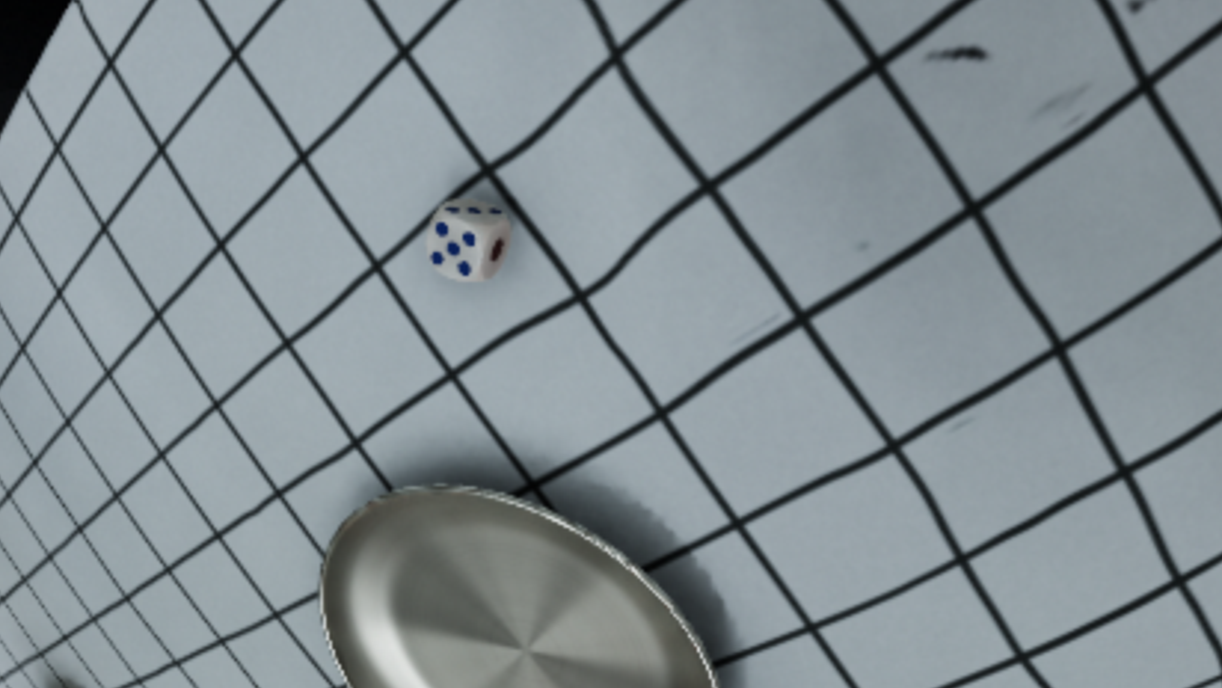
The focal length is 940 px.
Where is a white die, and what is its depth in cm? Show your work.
Pixel: (476, 238)
Edge pixels: (427, 240), (510, 240)
Size in the image = 510 - 427 = 83 px
Physical size ≈ 2.0 cm
Depth = focal length × physical size / size in the image = 940 × 2.0 / 83 = 22.7 cm
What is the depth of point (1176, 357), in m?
0.173
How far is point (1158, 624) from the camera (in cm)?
18.8
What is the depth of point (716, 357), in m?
0.221
